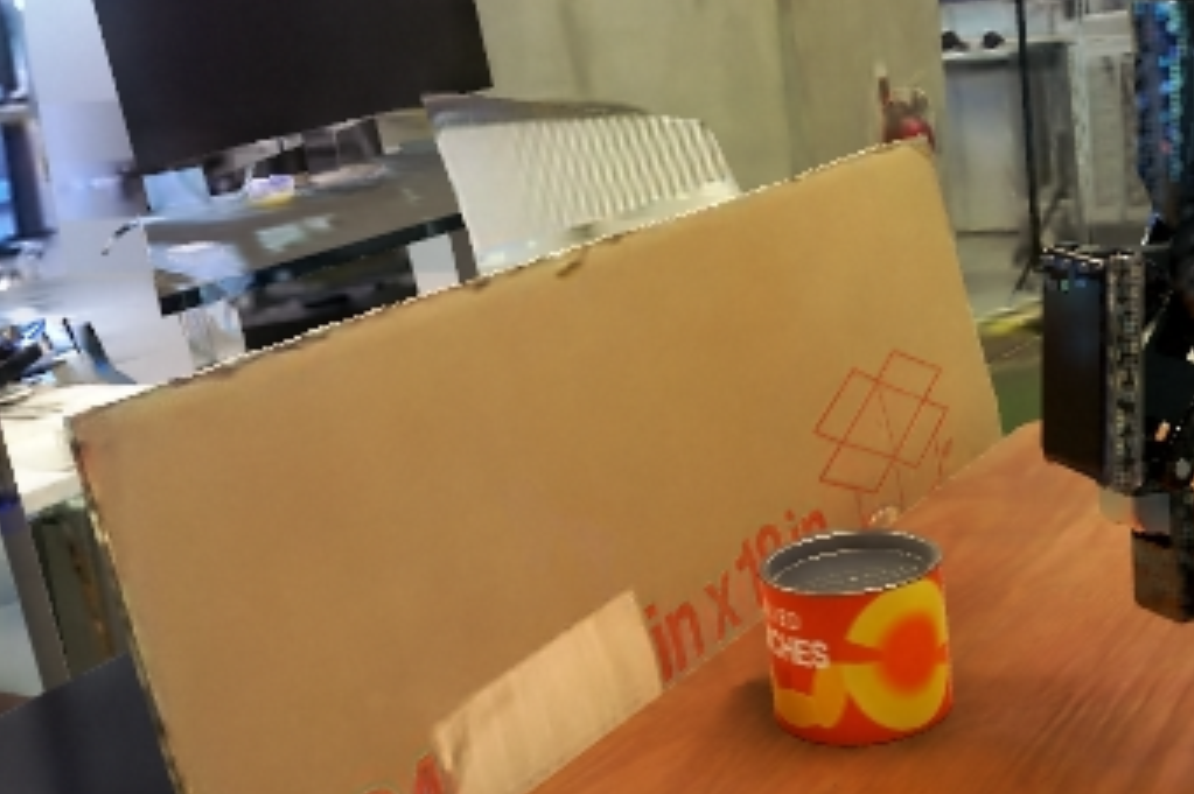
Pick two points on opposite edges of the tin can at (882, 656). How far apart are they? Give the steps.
Real span ≈ 6.2 cm
Edges: (770, 668), (948, 650)
Apparent span = √((948 - 770)² + (668 - 650)²) = 179 px
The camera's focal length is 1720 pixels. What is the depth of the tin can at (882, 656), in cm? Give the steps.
Depth = focal length · real span / apparent span = 1720 · 6.2 / 179 = 59.6 cm
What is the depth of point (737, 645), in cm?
69.1
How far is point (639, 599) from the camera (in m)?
0.69
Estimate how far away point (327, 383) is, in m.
0.57
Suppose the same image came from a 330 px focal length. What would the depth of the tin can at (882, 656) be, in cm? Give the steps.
Depth = focal length · real span / apparent span = 330 · 6.2 / 179 = 11.4 cm
